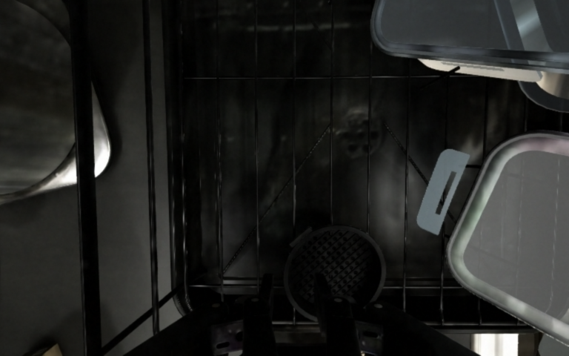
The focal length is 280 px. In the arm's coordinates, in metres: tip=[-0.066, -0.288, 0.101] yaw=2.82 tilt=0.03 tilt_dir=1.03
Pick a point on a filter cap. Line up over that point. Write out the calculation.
Filter cap: pixel (293, 277)
Where the gripper would land: (293, 277)
Offset right in the image ≈ 0.000 m
Offset up in the image ≈ 0.000 m
Image right, in the arm's axes = (cos(yaw), sin(yaw)) = (cos(2.82), sin(2.82)) = (-0.949, 0.316)
Image up, in the arm's axes = (-sin(yaw), cos(yaw)) = (-0.316, -0.949)
Move = offset right × image right + offset up × image up = 0.000 × (-0.949, 0.316) + 0.000 × (-0.316, -0.949) = (0.000, 0.000) m
Target = tip + move = (-0.066, -0.288) + (0.000, 0.000) = (-0.066, -0.288) m
Length of the move = √(0.000² + 0.000²) = 0.000 m
Lined up to begin with (within 0.02 m)? 0.000 < 0.02, so yes
